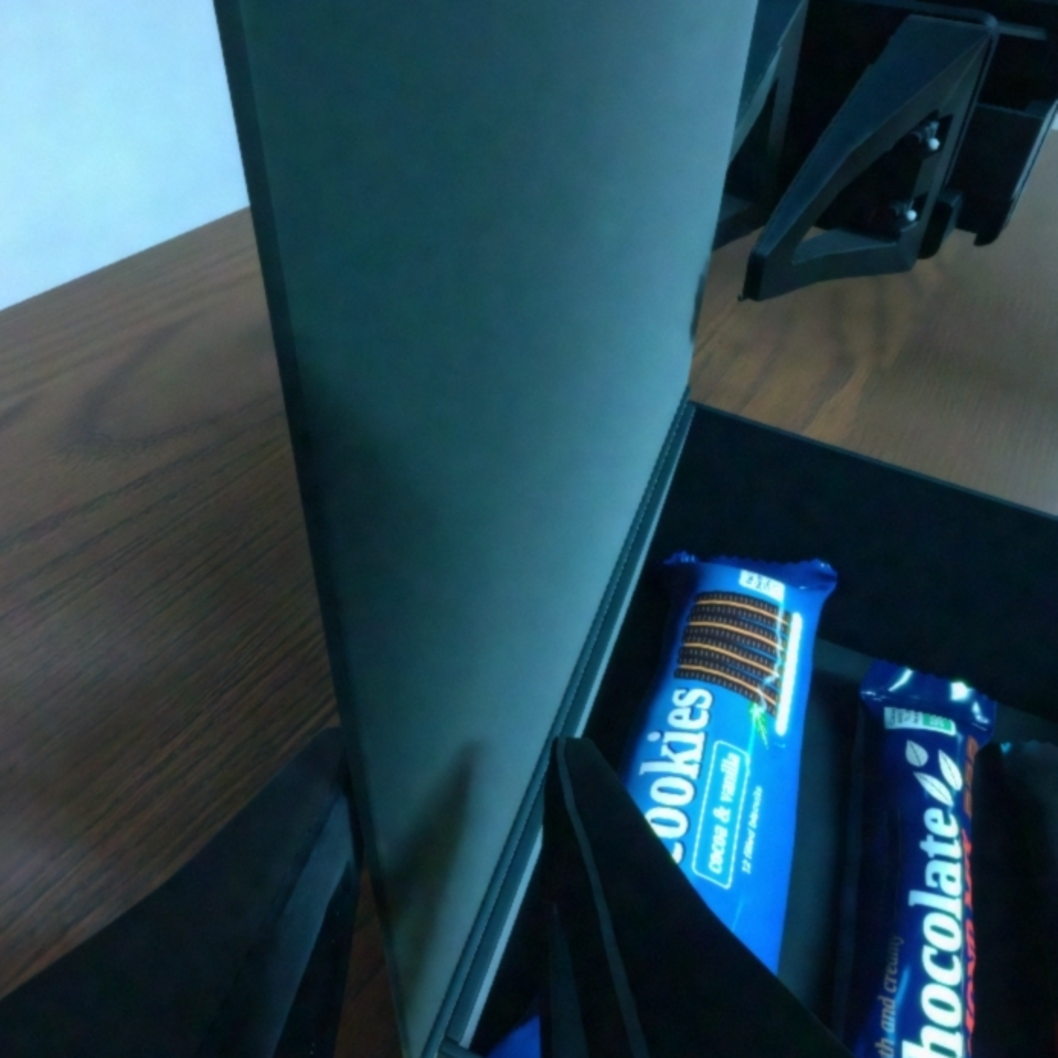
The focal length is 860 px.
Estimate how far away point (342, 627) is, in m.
0.063
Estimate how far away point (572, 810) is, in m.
0.075
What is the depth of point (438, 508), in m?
0.076
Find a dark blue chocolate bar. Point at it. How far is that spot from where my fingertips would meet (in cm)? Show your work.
Where the fingertips would meet: pixel (457, 770), depth ≈ 9.8 cm
Dark blue chocolate bar: pixel (894, 895), depth ≈ 21.8 cm
Forward = object depth − fingertip depth = 21.8 − 9.8 = 12.0 cm
Right of the fingertips ≈ 10.9 cm
Down from the fingertips ≈ 6.8 cm
Distance = √(forward² + right² + down²) = √(12.0² + 10.9² + 6.8²) = 17.6 cm
